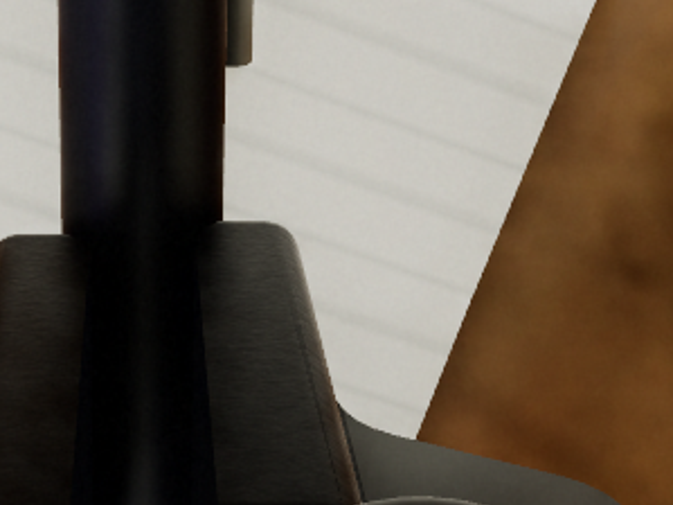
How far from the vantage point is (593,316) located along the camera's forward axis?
20.2 cm

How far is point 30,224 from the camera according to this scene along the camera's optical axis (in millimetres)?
186

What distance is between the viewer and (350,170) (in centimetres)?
18.9

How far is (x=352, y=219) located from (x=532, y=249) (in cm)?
2.3

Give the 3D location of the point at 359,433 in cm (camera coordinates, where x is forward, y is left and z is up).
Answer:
(8.0, -0.1, -0.9)

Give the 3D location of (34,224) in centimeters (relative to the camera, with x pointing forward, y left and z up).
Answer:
(18.6, 3.5, 0.3)

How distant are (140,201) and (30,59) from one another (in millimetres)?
90

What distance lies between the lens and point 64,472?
0.071 meters

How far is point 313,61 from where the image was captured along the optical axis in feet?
0.604

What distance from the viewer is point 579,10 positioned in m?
0.186

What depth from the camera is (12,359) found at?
0.081 meters

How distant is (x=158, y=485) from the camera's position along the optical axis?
102mm

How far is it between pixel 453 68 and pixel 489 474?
11.4cm

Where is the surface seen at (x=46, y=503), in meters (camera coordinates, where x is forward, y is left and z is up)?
(0.069, 0.012, -0.011)

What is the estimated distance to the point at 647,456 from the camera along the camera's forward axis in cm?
20.8
